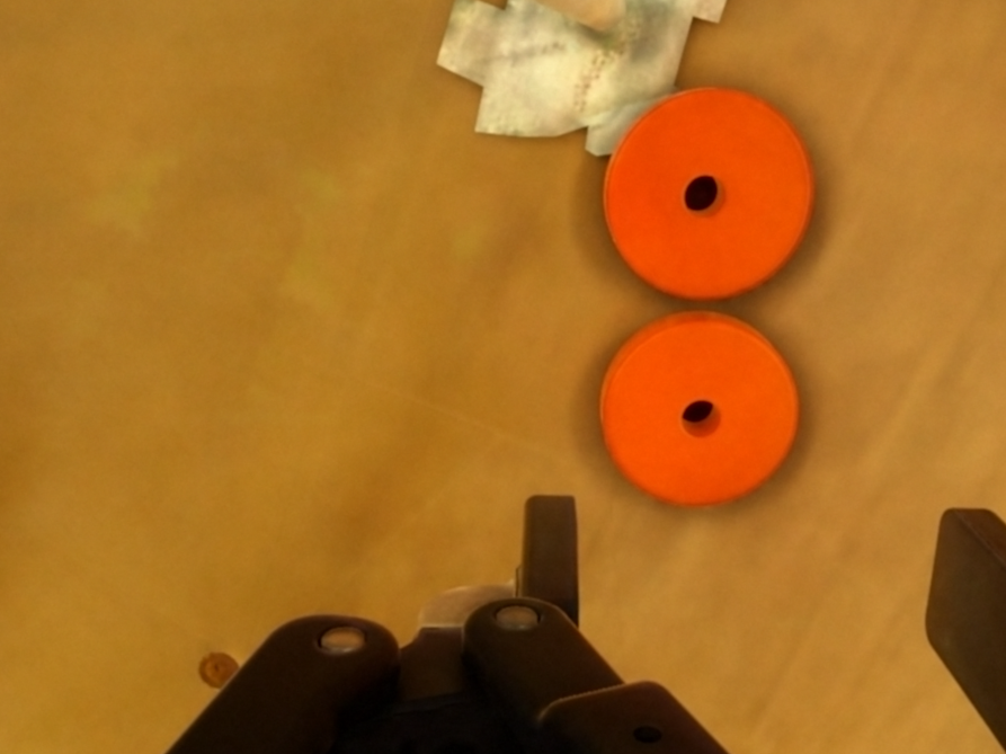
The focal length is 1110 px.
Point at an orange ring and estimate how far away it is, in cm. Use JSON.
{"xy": [637, 393], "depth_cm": 20.7}
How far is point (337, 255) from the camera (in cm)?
21.2
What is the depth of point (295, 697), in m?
0.104
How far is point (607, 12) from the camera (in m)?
0.177
